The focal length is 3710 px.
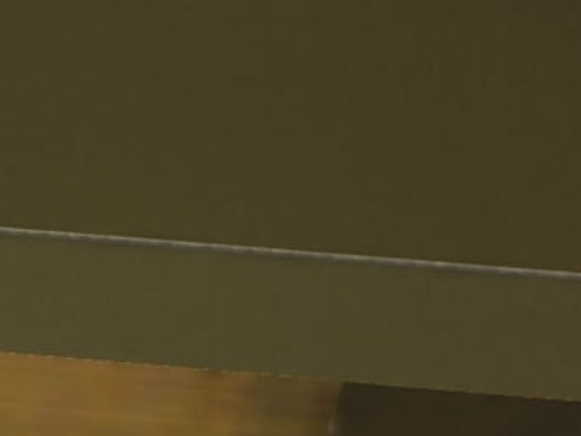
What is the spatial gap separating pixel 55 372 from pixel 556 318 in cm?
20.3

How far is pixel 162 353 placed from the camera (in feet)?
1.01

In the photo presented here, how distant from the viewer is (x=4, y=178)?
0.30 metres

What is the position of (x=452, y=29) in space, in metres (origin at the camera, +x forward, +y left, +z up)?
(0.284, -0.012, 0.014)

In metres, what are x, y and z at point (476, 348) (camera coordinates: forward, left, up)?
(0.303, -0.015, -0.011)

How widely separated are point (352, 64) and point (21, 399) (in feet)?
0.69

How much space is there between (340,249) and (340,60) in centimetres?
1.9

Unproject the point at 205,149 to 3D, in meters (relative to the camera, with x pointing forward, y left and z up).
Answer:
(0.295, 0.007, 0.005)

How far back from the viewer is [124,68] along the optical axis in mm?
291

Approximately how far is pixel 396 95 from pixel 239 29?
0.01 meters

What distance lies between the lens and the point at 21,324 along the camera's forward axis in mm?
310

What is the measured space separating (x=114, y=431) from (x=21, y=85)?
196 mm

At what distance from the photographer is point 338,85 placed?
0.29 meters

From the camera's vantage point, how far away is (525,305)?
0.30 metres

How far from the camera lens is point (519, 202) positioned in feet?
0.96

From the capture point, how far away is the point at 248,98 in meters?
0.29

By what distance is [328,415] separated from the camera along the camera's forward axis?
1.598ft
